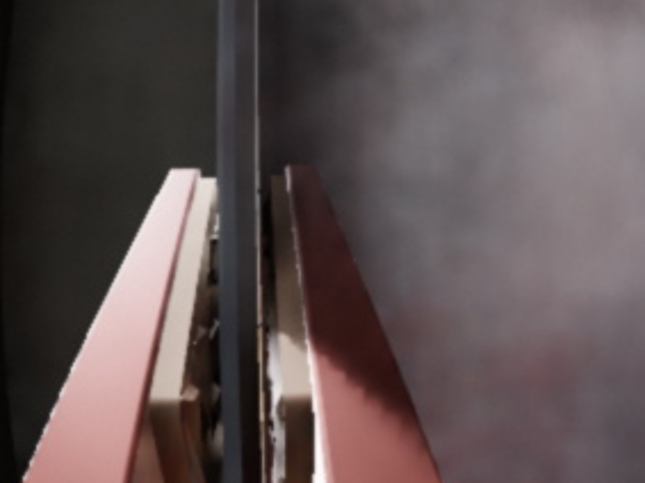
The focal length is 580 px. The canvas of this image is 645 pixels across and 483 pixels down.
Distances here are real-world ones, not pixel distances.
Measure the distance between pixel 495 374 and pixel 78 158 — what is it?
38.1cm

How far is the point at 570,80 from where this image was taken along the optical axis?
9.3cm

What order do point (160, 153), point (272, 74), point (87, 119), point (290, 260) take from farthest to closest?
1. point (87, 119)
2. point (160, 153)
3. point (272, 74)
4. point (290, 260)

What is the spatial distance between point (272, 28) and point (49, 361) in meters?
0.395

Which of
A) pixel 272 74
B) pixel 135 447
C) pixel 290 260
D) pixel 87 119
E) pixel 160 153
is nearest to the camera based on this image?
pixel 135 447

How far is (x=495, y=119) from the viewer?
0.091 metres

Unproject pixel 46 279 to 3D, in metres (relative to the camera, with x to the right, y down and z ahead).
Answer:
(-0.209, 0.028, 0.406)

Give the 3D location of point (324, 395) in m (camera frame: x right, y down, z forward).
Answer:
(0.000, 0.009, 0.034)

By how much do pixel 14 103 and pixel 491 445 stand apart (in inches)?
18.37

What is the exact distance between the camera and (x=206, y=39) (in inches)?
14.22

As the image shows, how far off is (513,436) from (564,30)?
0.071m

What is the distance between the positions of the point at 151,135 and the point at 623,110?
33.0 centimetres

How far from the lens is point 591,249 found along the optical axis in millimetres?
92

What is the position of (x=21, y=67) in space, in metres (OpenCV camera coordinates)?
(-0.250, -0.149, 0.427)

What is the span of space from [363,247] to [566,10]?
0.058 metres

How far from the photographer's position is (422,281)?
0.289 feet

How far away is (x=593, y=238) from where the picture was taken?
0.092 meters

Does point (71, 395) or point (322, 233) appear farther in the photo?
point (322, 233)

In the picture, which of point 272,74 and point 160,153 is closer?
point 272,74

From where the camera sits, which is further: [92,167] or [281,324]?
[92,167]

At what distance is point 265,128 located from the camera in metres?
0.087

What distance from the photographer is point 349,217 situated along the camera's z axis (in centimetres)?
8.8

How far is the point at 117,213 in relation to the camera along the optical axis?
1.254 feet
